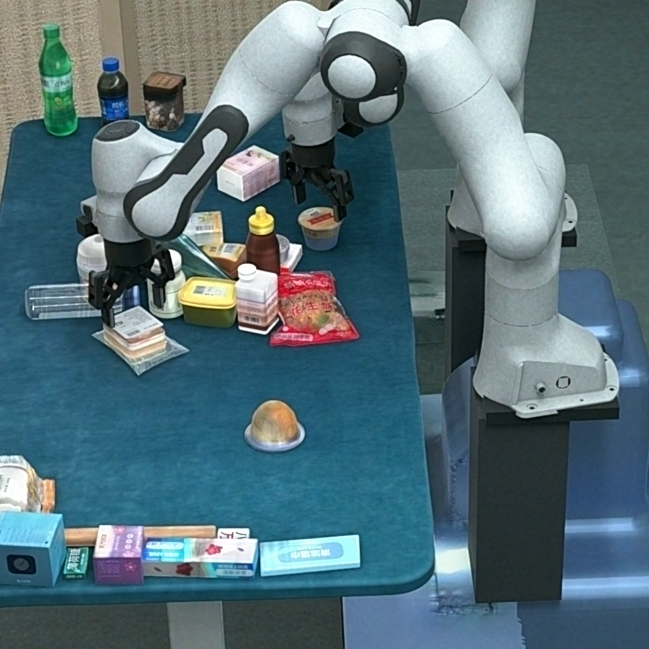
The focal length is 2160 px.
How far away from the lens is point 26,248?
374.3 cm

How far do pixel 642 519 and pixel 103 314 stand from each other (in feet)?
3.240

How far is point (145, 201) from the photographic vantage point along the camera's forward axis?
3.167 metres

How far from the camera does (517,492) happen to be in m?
3.380

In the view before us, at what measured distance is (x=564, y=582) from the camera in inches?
139.83

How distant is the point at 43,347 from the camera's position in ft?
11.439

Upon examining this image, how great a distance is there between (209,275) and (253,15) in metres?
1.192

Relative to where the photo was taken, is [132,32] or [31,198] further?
[132,32]

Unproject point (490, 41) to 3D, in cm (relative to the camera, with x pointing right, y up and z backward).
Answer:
(26.7, 45.4, -346.9)

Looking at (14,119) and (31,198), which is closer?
(31,198)

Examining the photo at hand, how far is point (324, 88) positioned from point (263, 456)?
0.649 metres

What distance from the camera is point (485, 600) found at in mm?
3501

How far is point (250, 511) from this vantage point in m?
3.122

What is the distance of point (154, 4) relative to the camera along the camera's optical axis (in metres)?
4.564

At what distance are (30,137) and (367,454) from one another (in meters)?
1.184

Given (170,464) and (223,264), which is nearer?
(170,464)

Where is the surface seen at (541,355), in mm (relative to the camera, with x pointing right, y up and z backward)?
(326, -46, -3251)
